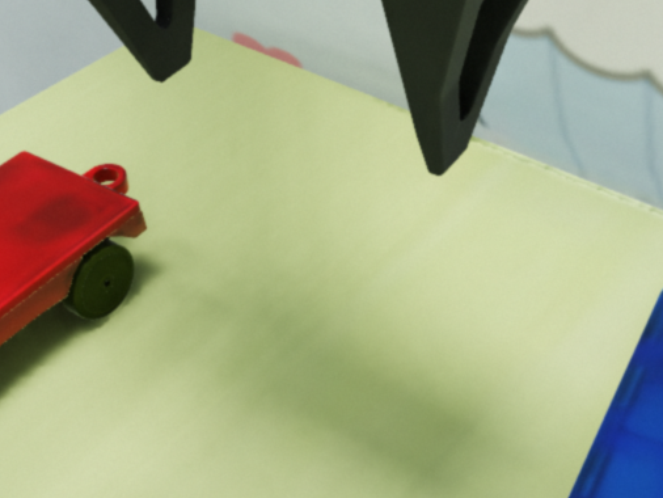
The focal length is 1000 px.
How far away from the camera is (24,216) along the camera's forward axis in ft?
1.429

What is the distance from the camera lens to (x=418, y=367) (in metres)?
0.415

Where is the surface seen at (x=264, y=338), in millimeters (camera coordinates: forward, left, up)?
(433, 29, -39)

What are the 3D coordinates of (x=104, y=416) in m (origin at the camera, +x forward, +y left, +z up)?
(0.406, 0.092, -0.068)

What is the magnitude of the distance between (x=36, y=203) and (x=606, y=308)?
0.255 metres

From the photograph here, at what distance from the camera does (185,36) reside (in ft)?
0.957

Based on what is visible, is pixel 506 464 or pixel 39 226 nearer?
pixel 506 464

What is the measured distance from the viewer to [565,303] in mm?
439

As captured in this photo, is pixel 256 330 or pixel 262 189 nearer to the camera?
pixel 256 330

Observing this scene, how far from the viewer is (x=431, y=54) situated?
0.201 m

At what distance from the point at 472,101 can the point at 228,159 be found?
30.8 centimetres

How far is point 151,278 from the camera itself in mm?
467

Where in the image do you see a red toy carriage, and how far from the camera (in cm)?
[37, 243], 42.2 cm

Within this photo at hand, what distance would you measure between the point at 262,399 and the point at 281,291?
2.51 inches

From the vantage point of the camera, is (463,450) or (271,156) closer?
(463,450)

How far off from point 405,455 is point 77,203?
0.181 metres

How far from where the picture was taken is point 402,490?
1.213ft

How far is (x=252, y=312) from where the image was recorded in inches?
17.55
